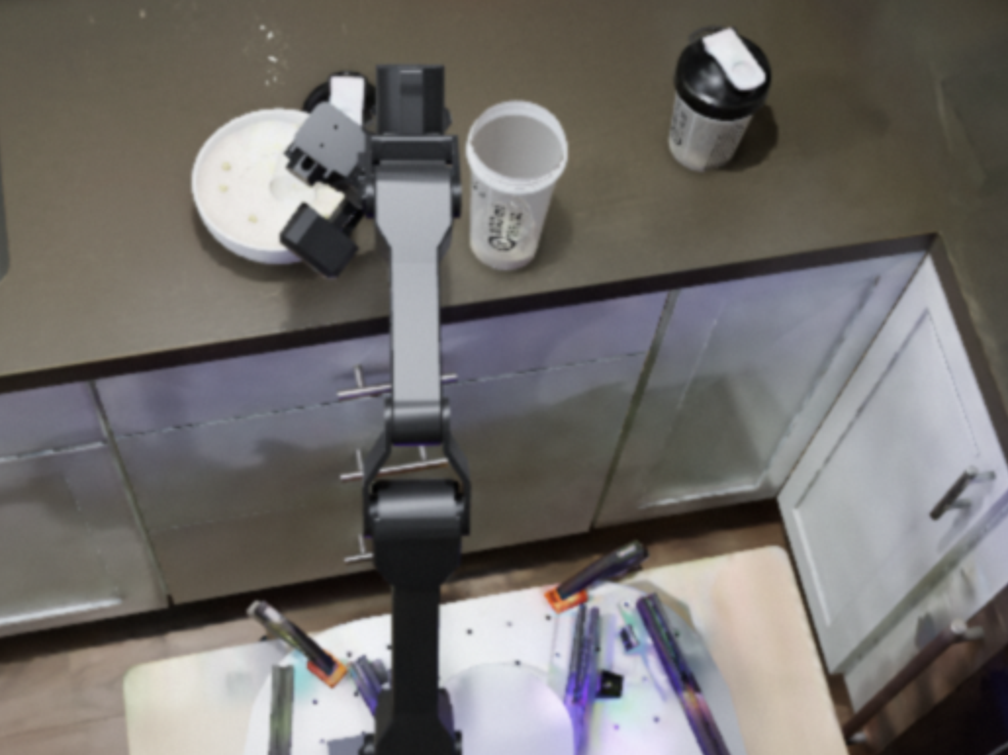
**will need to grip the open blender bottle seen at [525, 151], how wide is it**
Approximately 0.3 feet.

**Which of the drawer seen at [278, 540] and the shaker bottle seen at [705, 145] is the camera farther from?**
The drawer.

